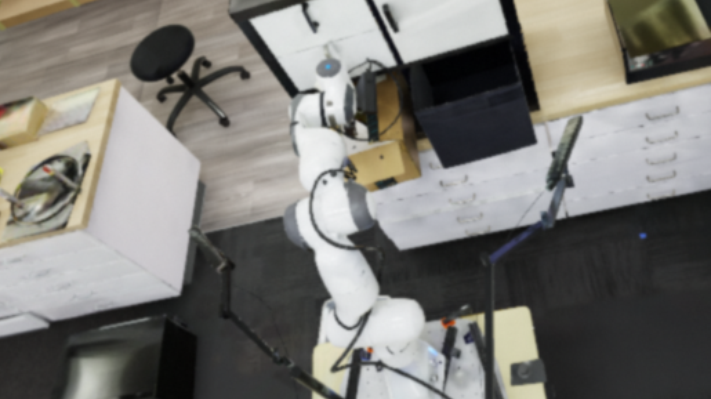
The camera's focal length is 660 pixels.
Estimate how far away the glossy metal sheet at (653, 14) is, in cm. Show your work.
Physical size: about 24.7 cm
Edge pixels: (617, 25), (695, 3)
Size in the image = sqrt((695 - 617)^2 + (25 - 3)^2) = 81 px
Distance = focal length * physical size / size in the image = 660 * 24.7 / 81 = 201.3 cm
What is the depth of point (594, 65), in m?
2.31
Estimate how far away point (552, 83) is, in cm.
232.1
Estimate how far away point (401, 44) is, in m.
1.97
